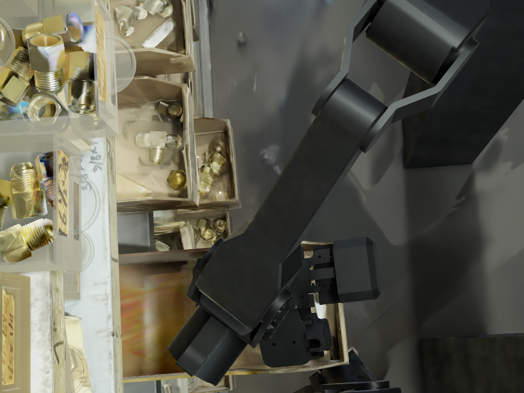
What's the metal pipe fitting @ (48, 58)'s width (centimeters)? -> 2.2 cm.
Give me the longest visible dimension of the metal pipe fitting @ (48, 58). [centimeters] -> 3.9 cm.
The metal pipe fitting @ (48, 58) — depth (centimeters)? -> 62.1 cm.
